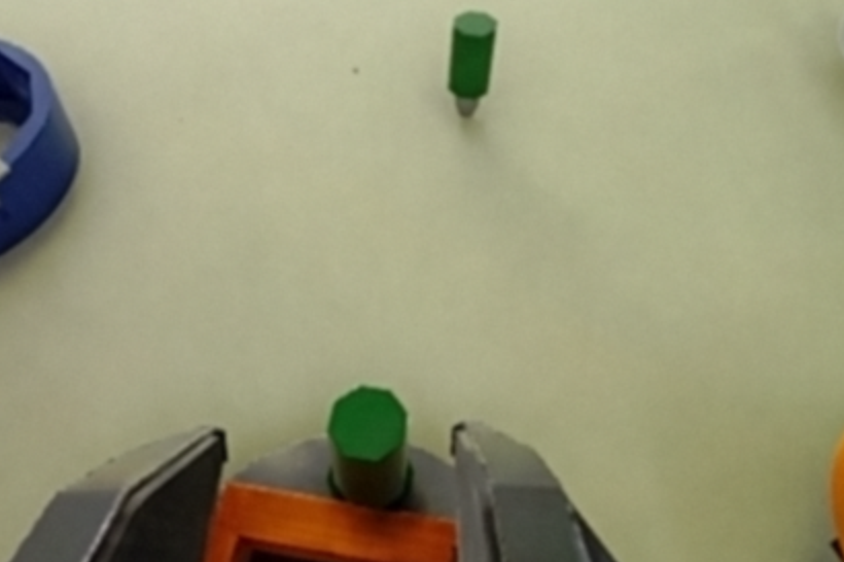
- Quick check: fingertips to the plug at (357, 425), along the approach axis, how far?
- 6 millimetres.
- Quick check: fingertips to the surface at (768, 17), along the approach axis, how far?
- 158 millimetres.
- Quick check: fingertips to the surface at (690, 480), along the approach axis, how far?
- 30 millimetres.
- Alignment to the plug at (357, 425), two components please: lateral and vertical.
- 3 millimetres to the right and 1 millimetre up.
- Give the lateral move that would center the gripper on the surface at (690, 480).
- 63 millimetres to the right.
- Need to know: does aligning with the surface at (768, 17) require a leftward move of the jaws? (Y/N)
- N.
